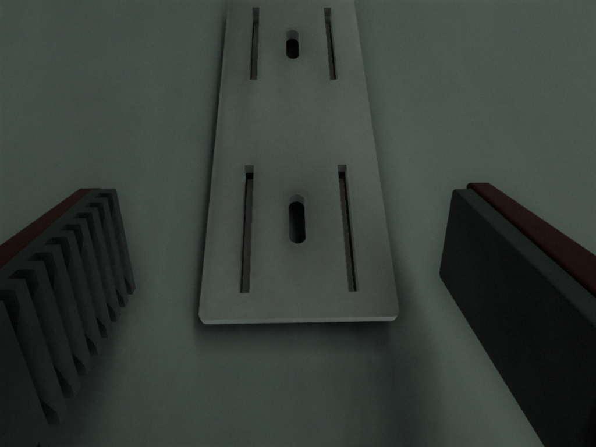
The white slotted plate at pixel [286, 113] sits 113 millimeters from the camera.
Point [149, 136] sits 118 millimeters from the camera.
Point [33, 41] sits 137 millimeters from the camera.
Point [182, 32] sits 140 millimeters from the camera.
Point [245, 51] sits 125 millimeters from the camera.
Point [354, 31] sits 131 millimeters from the camera.
